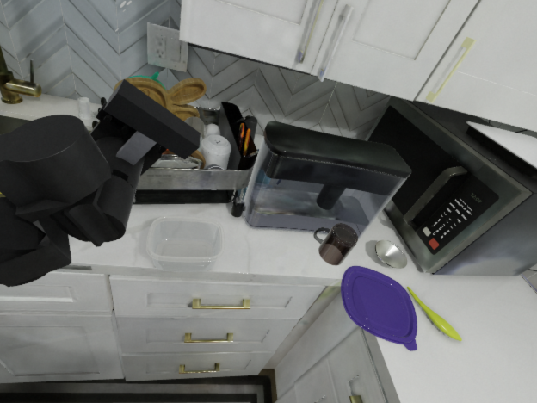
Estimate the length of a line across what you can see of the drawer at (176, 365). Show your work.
True size ≈ 52.3 cm
Edge pixels: (123, 366), (265, 364)
Size in the image = √((265 − 123)² + (366 − 364)²) = 142 px
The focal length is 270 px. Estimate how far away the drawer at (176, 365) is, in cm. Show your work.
Distance from the camera = focal length × true size / size in the image = 270 × 52.3 / 142 = 99.4 cm
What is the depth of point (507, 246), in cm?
71.4
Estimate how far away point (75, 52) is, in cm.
85.1
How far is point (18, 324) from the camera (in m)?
0.682
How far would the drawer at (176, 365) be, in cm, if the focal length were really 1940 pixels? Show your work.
Distance from the camera = focal length × true size / size in the image = 1940 × 52.3 / 142 = 714.5 cm
